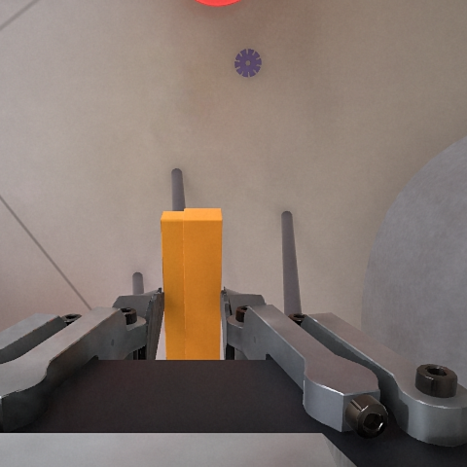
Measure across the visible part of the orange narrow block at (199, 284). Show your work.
Real size ~ 2.2 cm
Edge pixels: (163, 284), (221, 284)
Apparent size = 221 - 163 = 58 px
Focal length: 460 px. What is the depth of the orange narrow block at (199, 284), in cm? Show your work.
Depth = focal length * real size / apparent size = 460 * 2.2 / 58 = 17.4 cm
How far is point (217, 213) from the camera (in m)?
0.17
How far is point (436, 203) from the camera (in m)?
0.46
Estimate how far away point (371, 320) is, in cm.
55.3
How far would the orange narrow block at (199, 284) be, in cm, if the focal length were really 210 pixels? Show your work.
Depth = focal length * real size / apparent size = 210 * 2.2 / 58 = 8.0 cm
